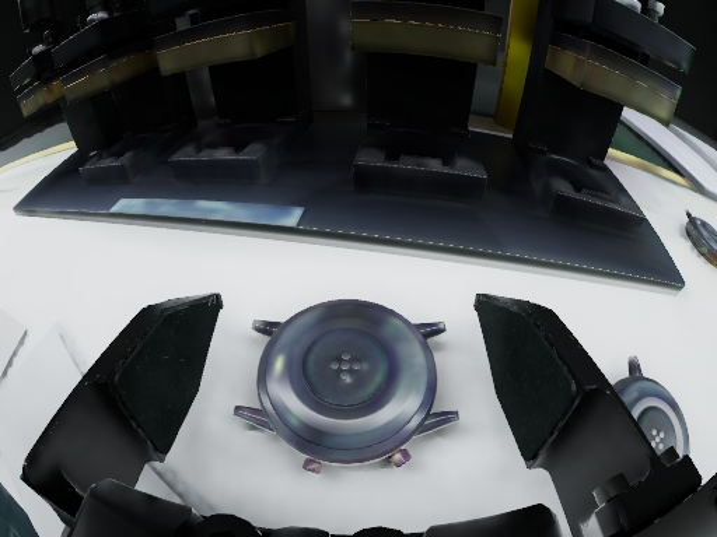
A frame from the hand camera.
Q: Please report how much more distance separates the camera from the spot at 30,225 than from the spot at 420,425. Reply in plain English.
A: It's 86 millimetres farther away.
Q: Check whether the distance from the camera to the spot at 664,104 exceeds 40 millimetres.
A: yes
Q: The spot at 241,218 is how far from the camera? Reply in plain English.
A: Approximately 130 millimetres.
